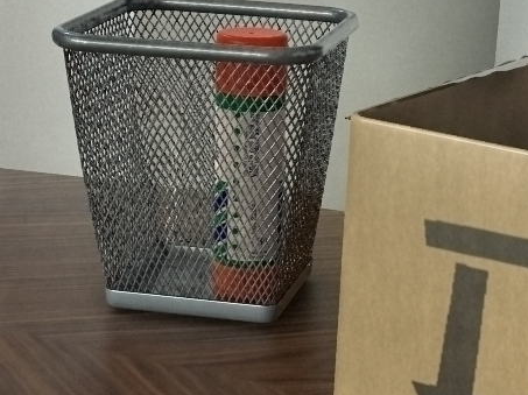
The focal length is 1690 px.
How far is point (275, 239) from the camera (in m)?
0.654
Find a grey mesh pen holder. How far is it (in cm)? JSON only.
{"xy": [162, 287], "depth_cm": 64.2}
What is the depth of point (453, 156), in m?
0.485
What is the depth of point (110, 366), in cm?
59.3
